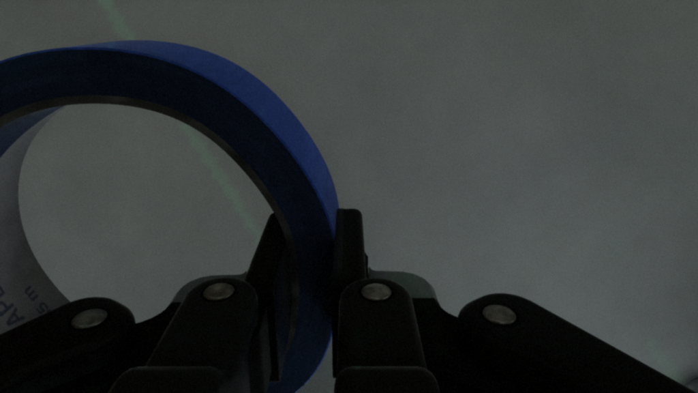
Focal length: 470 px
From this vantage point, how far off is pixel (78, 325)? Answer: approx. 70 millimetres
Measure how far pixel (662, 252) and pixel (551, 76) are from each other. Answer: approx. 100 millimetres
Check: pixel (662, 252) nearer than 300 millimetres to camera? (Y/N) Answer: Y
